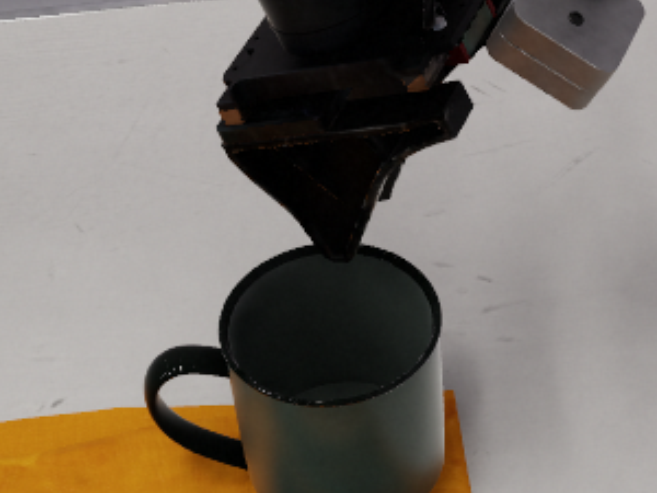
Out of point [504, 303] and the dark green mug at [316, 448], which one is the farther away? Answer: point [504, 303]
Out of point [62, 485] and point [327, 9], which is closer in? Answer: point [327, 9]
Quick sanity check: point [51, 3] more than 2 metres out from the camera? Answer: no
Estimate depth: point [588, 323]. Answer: approx. 0.896 metres
